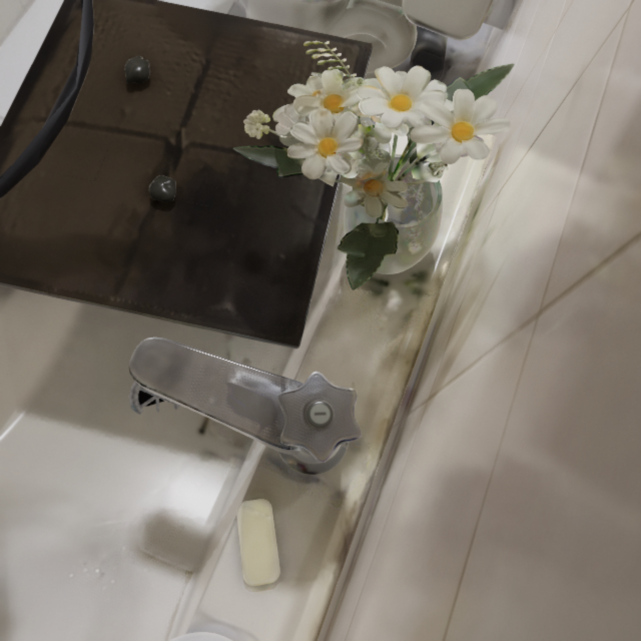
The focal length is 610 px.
Tell me the distance from the viewpoint to the spot at (32, 151).
[1] 18.3 inches
[2] 9.0 inches
Answer: [2]
does the camera sit more than 7 inches from the daisy bouquet at (338, 123)
[1] No
[2] Yes
Answer: [2]
Next, the distance between the spot at (415, 253) and the chrome tap knob at (314, 420).
[1] 11.0 inches
[2] 6.0 inches
Answer: [2]
Give me the depth of the chrome tap knob at (314, 420).
[1] 71.8 inches
[2] 13.1 inches
[3] 40.7 inches
[4] 23.1 inches
Answer: [2]
The spot at (310, 221) and the cream soap bar at (260, 524): which one is nearer to the camera?
[1] the cream soap bar at (260, 524)
[2] the spot at (310, 221)
Answer: [1]
Of the spot at (415, 253) and the spot at (371, 113), which lies nearer to the camera?
[1] the spot at (415, 253)
[2] the spot at (371, 113)
Answer: [2]
Find the depth of the spot at (71, 166).
[1] 12.4 inches
[2] 28.4 inches
[3] 18.7 inches
Answer: [3]
Estimate the distance that separates the cream soap bar at (260, 524) and the spot at (230, 131).
[1] 5.9 inches
[2] 11.9 inches
Answer: [2]
